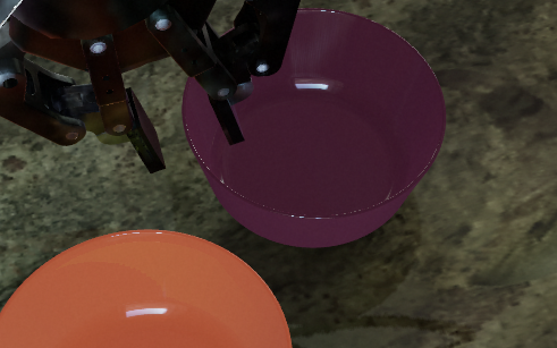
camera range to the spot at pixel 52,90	531 millimeters.
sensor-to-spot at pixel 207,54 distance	497 millimeters.
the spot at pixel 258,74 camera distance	521 millimeters.
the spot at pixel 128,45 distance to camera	489 millimeters.
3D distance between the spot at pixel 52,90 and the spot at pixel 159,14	81 millimeters.
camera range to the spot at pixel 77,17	432 millimeters.
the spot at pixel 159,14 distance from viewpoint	471 millimeters.
